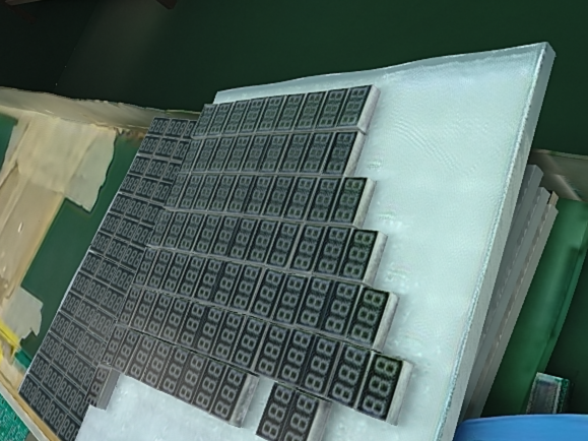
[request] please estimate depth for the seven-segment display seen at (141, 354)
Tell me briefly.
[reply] Roughly 0.352 m.
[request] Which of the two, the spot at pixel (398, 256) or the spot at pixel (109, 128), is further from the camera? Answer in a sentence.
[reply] That would be the spot at pixel (109, 128).
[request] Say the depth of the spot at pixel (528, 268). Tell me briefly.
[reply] Depth: 0.292 m.
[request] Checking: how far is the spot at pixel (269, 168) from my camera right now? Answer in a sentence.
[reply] It's 0.343 m away.
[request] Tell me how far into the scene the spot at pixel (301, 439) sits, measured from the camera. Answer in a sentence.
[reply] Its depth is about 0.259 m.
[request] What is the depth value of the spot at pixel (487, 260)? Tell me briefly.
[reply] About 0.247 m from the camera.
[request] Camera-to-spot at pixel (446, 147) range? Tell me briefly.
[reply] Estimated at 0.279 m.
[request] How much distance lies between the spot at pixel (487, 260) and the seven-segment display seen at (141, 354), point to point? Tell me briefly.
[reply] Estimated: 0.193 m.
